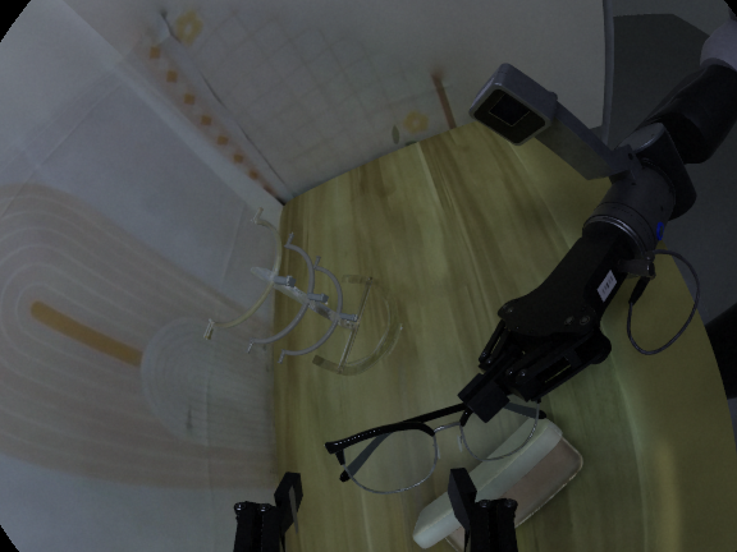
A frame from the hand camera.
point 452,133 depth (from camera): 492 mm
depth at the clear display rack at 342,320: 378 mm
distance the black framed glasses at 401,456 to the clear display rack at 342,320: 236 mm
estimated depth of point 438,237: 415 mm
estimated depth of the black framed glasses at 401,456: 152 mm
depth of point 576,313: 132 mm
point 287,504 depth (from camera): 100 mm
